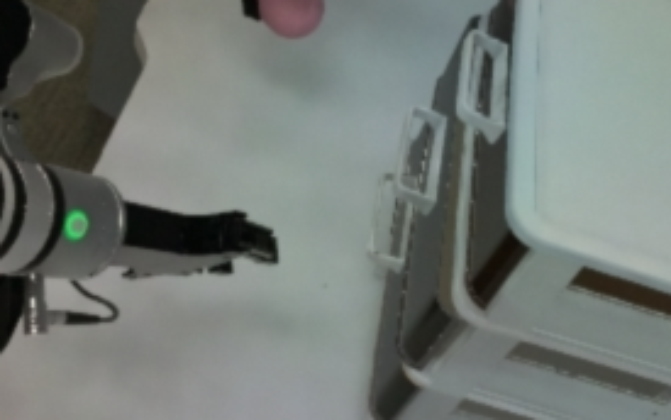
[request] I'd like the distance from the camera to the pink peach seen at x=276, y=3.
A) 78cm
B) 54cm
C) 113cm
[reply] A
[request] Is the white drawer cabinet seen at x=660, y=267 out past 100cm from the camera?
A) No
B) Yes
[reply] A
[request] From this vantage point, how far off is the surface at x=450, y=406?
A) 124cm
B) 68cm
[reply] B
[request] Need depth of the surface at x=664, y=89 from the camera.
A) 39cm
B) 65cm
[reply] B
